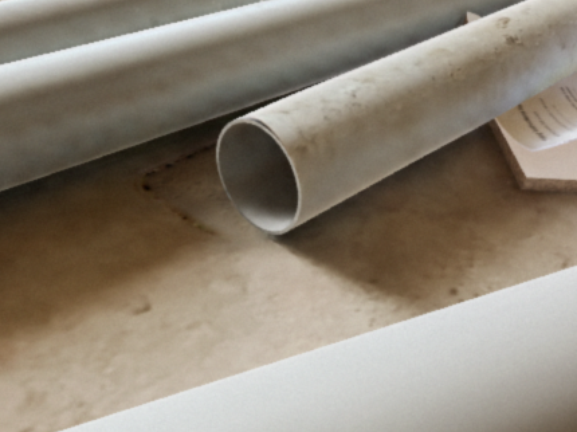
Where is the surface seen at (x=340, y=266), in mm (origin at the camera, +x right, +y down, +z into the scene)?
(32, 31, 467)

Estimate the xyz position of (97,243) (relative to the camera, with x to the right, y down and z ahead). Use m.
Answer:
(-0.115, 0.017, 0.448)

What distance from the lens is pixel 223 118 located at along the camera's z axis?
574mm

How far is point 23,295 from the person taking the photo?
1.340 feet

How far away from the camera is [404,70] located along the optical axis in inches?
19.99

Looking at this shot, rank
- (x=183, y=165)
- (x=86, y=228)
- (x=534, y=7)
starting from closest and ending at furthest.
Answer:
(x=86, y=228)
(x=183, y=165)
(x=534, y=7)

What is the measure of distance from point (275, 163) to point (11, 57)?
192mm

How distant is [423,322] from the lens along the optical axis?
29.8 centimetres

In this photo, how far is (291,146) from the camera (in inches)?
16.98

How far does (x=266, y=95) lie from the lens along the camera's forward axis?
0.57 meters

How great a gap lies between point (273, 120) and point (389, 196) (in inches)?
5.01

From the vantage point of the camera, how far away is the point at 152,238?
1.507 feet

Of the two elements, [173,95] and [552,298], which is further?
[173,95]

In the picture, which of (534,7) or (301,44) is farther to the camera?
(534,7)

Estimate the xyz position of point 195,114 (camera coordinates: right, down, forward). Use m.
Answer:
(-0.066, -0.072, 0.525)

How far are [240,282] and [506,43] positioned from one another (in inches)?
11.25

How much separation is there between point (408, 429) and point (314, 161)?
8.65 inches

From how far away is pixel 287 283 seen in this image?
448mm

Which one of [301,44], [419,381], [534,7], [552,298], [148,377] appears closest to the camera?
[419,381]

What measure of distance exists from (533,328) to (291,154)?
184 millimetres

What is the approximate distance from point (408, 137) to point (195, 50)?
158 mm

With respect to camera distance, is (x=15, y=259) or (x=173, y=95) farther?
(x=173, y=95)

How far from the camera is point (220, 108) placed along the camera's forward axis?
0.54m
